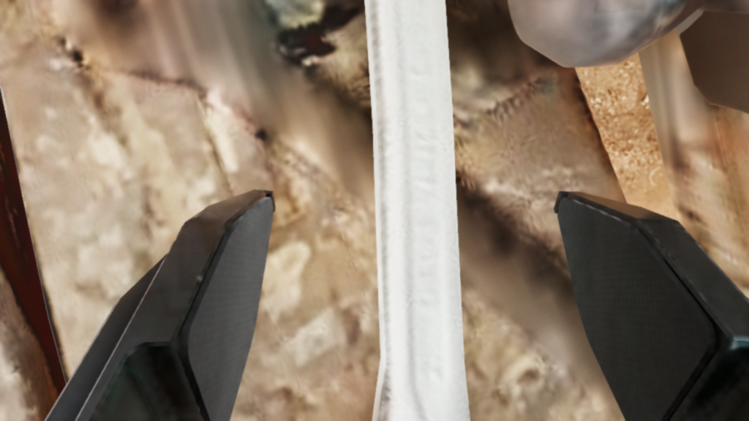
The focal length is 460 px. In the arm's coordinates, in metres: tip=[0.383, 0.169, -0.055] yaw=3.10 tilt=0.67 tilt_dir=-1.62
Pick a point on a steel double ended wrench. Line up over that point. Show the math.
Steel double ended wrench: pixel (401, 136)
Going straight down, the gripper lands at: (415, 201)
Error right in the picture ≈ -0.004 m
Error up in the picture ≈ 0.018 m
Picture right, in the arm's axes = (cos(yaw), sin(yaw)) = (cos(3.10), sin(3.10)) = (-0.999, 0.042)
Picture up, in the arm's axes = (-sin(yaw), cos(yaw)) = (-0.042, -0.999)
Move = error right · picture right + error up · picture up = -0.004 · (-0.999, 0.042) + 0.018 · (-0.042, -0.999) = (0.003, -0.018) m
Goal = tip + move = (0.383, 0.169) + (0.003, -0.018) = (0.386, 0.151) m
Distance to move = √(0.003² + (-0.018)²) = 0.018 m
Already lined up (within 0.02 m)? 0.018 < 0.02, so yes
